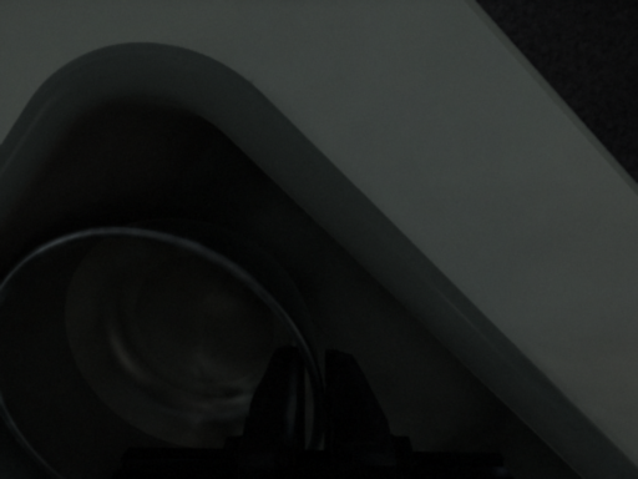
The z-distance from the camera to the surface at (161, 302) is 18.6 cm.
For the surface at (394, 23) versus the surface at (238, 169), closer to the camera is the surface at (394, 23).
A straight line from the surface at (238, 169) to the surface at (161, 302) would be 6.7 cm long.
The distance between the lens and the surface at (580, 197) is 10.5 cm.
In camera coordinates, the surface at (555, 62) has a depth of 65.9 cm.
